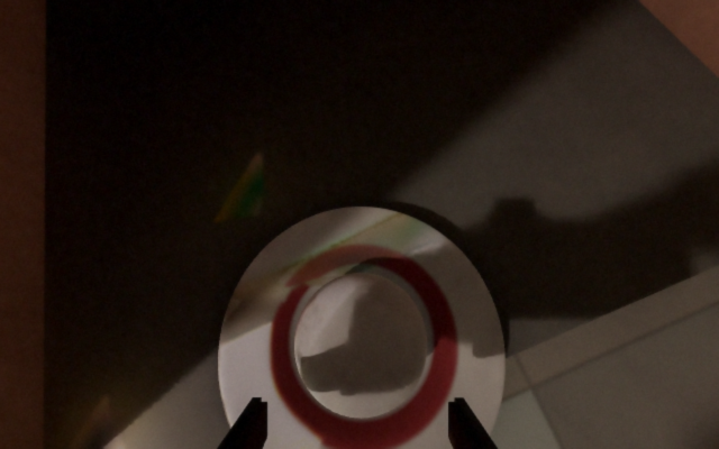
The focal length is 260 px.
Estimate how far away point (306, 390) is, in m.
0.164
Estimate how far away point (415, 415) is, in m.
0.153
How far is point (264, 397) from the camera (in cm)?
15.1
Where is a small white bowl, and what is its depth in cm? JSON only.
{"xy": [358, 317], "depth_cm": 13.5}
